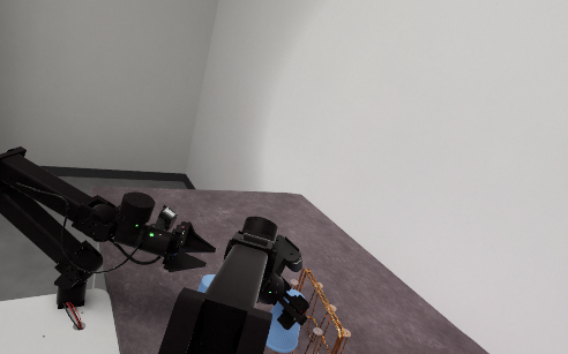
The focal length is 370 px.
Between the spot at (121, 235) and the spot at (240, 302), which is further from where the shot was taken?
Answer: The spot at (121, 235).
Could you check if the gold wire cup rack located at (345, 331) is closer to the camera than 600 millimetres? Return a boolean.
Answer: False
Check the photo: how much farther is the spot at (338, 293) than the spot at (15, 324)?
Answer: 414 millimetres.
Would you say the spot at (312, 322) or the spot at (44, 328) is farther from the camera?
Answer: The spot at (312, 322).
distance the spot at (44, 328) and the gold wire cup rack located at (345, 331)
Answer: 646 millimetres.
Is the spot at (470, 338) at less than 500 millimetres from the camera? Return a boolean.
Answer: False
